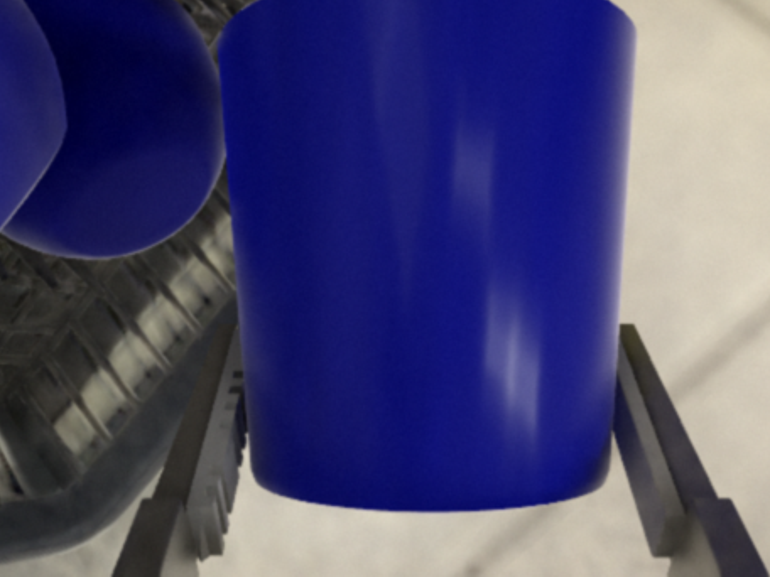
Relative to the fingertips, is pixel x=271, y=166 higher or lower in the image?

higher

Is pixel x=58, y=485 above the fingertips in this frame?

no

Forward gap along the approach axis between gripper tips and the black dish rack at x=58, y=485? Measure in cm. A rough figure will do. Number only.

13

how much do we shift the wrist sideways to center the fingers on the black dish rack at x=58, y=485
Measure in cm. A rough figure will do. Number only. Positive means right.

-17

